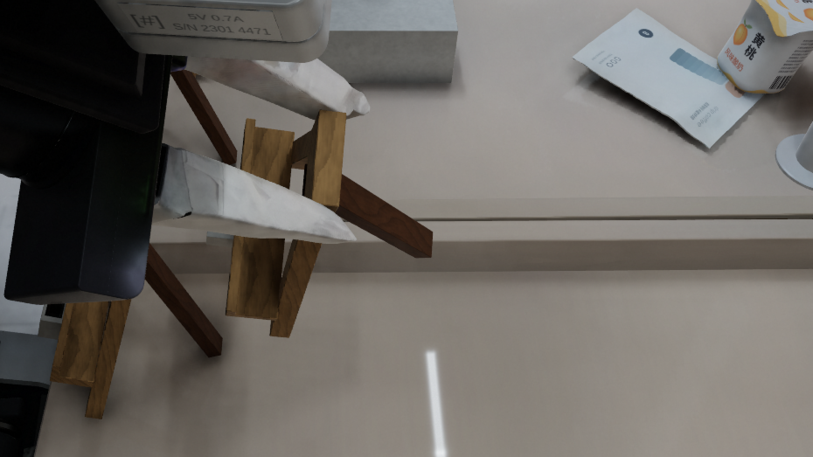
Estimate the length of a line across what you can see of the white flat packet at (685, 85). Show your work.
Real size: about 12.0 cm
Edges: (604, 32), (737, 120)
Size in pixels = sqrt((737 - 604)^2 + (120 - 32)^2) = 159 px
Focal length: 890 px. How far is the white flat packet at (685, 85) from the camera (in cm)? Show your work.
Distance from the camera = focal length * real size / size in pixels = 890 * 12.0 / 159 = 67.2 cm
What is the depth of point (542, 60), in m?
0.68
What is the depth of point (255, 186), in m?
0.26
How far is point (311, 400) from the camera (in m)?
0.49
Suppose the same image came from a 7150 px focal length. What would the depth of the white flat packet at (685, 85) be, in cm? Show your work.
Distance from the camera = focal length * real size / size in pixels = 7150 * 12.0 / 159 = 539.6 cm
